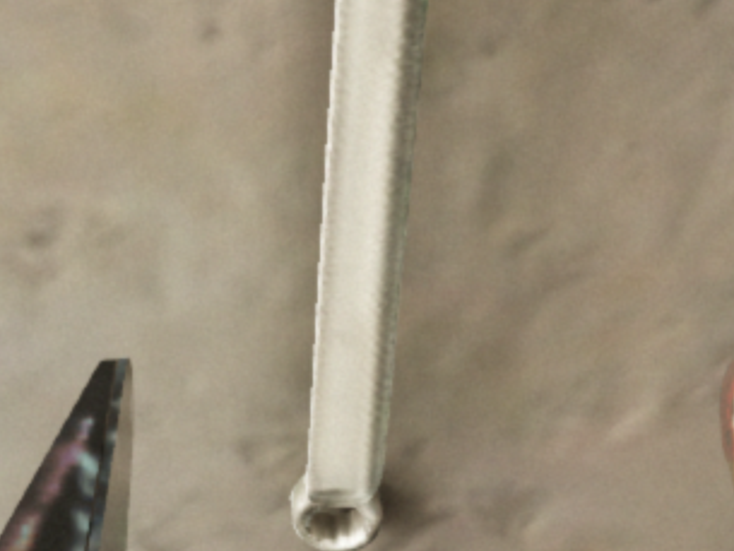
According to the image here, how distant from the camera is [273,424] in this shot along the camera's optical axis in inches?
6.93

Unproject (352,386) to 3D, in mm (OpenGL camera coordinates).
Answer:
(-2, -13, -157)

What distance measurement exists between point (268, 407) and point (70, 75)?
0.173ft

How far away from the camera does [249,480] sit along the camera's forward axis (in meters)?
0.182

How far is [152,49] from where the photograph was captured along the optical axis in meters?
0.142

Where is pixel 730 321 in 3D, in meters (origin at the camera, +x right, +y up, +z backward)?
(0.044, -0.006, -0.172)

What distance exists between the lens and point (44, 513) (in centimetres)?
7.8

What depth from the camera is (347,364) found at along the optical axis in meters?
0.155

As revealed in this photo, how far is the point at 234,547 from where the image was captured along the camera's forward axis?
0.623 feet

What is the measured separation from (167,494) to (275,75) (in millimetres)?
65

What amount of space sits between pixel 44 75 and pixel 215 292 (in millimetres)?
34

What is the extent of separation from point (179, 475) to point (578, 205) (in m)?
0.063

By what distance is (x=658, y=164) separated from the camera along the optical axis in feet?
0.514

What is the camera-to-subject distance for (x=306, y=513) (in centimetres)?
17.6
